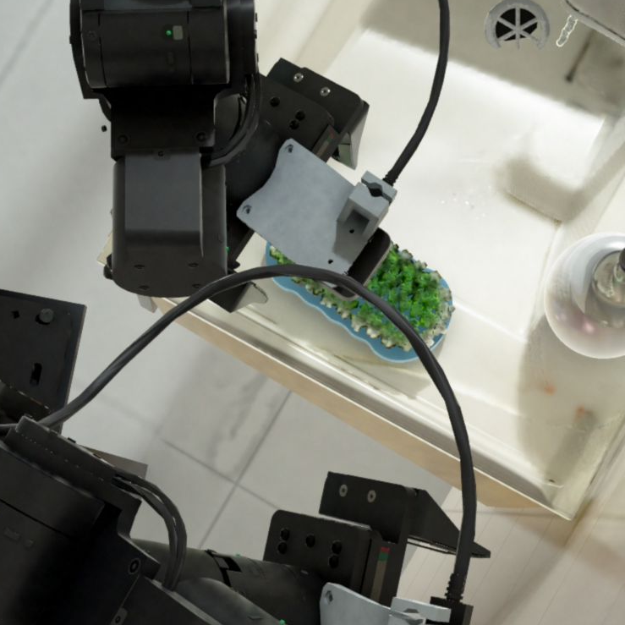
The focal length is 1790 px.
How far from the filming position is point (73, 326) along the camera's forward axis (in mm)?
1129

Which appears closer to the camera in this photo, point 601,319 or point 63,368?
point 601,319

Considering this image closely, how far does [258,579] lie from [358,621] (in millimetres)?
45

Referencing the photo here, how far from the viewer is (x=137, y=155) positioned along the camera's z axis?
86.0 cm

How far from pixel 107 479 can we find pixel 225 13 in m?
0.253

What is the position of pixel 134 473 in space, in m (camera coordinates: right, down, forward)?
(-0.185, 0.166, 1.856)

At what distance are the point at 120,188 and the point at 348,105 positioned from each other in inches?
6.71

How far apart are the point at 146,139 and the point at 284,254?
12.1 cm

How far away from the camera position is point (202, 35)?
0.824 meters

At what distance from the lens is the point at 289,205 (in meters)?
0.956

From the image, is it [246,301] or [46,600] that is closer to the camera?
[46,600]

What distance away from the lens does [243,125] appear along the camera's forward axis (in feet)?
2.873

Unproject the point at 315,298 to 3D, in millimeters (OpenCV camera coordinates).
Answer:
(2, -8, 1120)

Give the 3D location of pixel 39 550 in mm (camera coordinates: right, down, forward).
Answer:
(-102, 89, 668)

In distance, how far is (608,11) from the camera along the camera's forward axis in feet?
3.622

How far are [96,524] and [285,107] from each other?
0.351 m

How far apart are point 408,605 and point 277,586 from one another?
73mm

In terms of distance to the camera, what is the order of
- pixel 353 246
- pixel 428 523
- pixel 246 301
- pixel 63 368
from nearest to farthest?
pixel 428 523 < pixel 353 246 < pixel 246 301 < pixel 63 368

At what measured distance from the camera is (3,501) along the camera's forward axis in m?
0.665

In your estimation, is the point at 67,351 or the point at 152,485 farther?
the point at 67,351

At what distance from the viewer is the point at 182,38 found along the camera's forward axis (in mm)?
823

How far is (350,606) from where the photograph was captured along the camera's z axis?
0.741 m

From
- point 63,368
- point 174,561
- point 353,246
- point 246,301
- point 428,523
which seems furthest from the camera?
point 63,368
